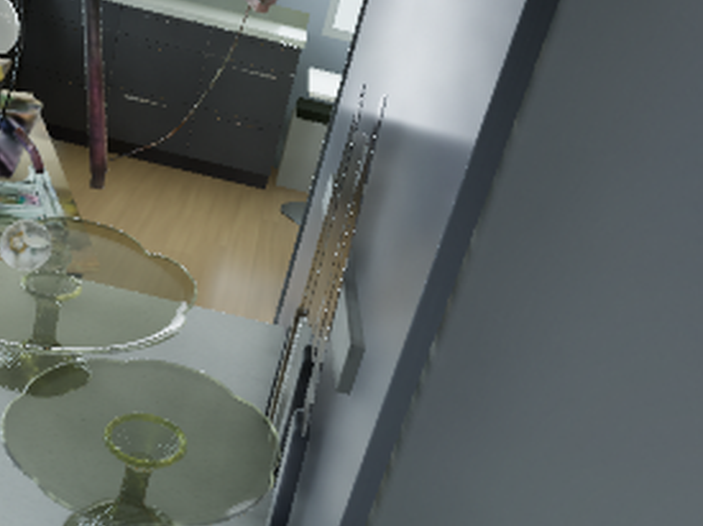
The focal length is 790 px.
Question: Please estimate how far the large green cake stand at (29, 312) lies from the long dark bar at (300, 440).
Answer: About 0.320 m

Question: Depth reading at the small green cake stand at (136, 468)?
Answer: About 0.565 m

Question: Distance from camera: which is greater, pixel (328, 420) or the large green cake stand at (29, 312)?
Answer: The large green cake stand at (29, 312)

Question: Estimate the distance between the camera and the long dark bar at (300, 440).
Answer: About 0.577 m

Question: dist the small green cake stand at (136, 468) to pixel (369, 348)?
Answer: About 0.213 m

